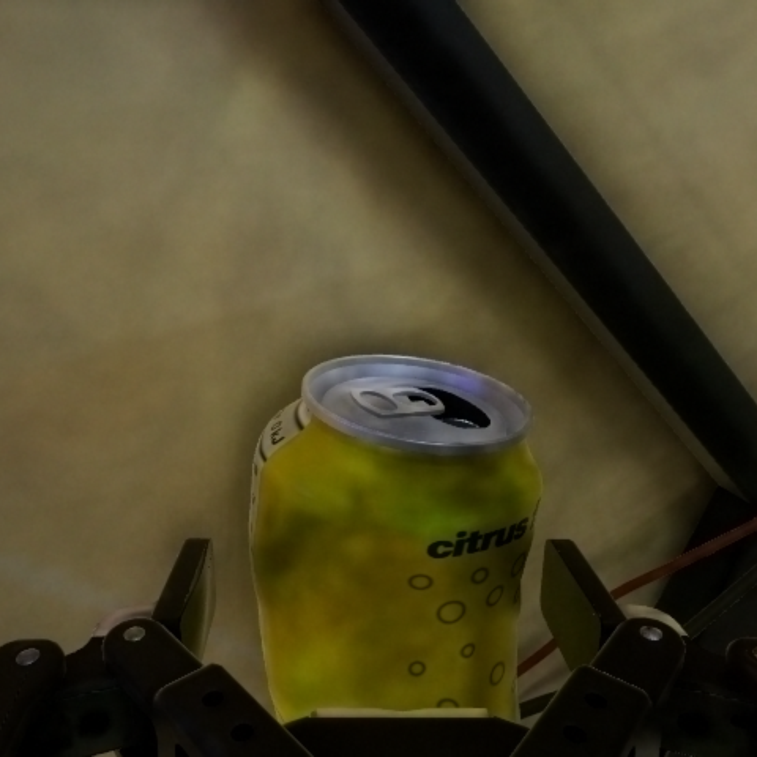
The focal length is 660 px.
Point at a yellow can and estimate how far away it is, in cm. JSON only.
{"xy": [432, 595], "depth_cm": 14.7}
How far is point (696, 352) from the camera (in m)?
0.21
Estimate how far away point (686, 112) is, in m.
0.19
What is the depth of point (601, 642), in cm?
13.6
